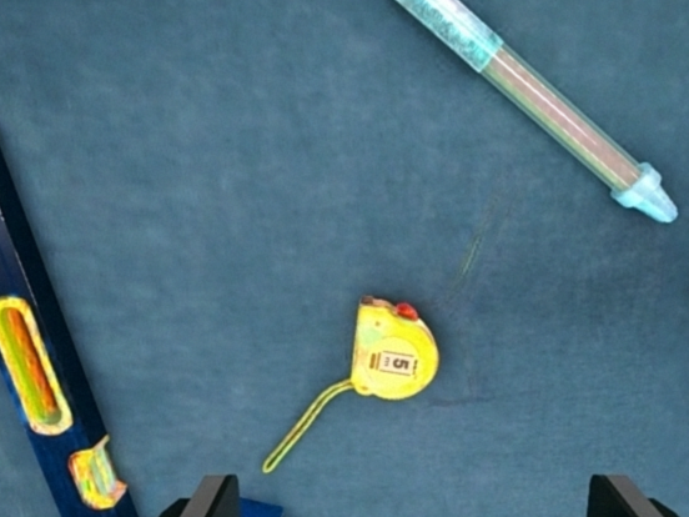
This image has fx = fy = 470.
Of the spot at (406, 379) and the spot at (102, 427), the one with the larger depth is the spot at (102, 427).
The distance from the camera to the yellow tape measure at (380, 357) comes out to 13.7 inches.
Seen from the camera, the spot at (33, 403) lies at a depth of 15.2 inches.
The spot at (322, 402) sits 14.9 inches from the camera.
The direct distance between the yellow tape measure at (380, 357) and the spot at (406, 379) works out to 1.0 inches.
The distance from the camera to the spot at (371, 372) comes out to 13.8 inches.
